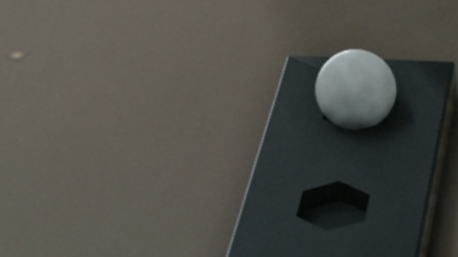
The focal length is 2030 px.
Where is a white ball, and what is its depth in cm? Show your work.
Position in the image: (365, 83)
Edges: (355, 49), (355, 130)
Size in pixels = 130 - 49 = 81 px
Real size: about 2.0 cm
Distance = focal length * real size / size in pixels = 2030 * 2.0 / 81 = 50.1 cm
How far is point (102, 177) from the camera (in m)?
0.512
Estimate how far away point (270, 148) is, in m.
0.497
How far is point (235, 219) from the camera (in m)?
0.492
